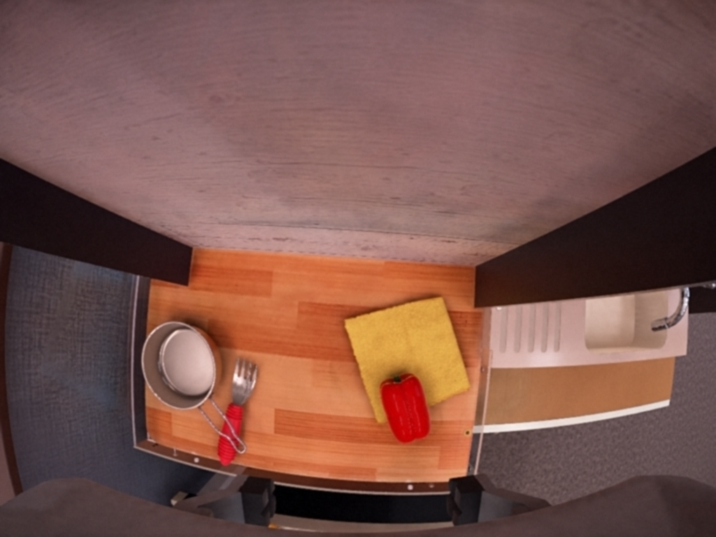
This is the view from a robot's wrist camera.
| camera-to-silver metal pan at <179, 380> distance (inches) | 14 |
| camera-to-red handled fork at <234, 414> distance (inches) | 13 |
| the point at <235, 424> or the point at <666, 73> in front | point at <666, 73> |
| sensor-to-red bell pepper at <413, 424> distance (inches) | 12 |
